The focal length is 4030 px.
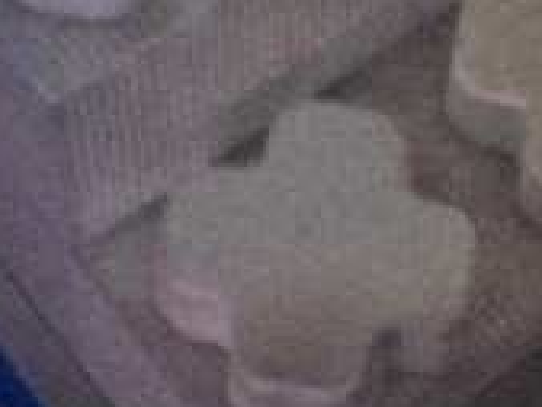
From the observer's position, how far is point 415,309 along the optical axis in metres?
1.640

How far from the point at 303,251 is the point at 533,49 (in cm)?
13.3

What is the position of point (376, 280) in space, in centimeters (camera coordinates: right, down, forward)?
(4.3, 3.1, 164.6)

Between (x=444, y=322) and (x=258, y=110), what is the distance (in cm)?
13.6

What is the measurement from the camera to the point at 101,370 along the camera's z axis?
5.924 ft

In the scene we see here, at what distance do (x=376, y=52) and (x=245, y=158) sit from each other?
0.244ft

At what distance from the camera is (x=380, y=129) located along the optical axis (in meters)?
1.672

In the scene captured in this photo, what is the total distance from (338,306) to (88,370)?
8.87 inches

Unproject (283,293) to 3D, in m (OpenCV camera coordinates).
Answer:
(0.005, 0.037, 1.644)

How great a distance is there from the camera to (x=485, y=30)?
1.689 m

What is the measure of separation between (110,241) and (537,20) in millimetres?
203

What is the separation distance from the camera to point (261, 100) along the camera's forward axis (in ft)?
5.587

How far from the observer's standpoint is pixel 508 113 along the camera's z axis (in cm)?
168.7

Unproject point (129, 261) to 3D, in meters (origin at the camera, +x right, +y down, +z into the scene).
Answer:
(-0.060, 0.024, 1.707)

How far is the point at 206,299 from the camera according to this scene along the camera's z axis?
164.9 cm

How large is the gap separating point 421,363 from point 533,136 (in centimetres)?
10.6

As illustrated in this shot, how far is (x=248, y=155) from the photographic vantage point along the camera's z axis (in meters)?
1.725

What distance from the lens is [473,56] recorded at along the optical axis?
1.685 metres
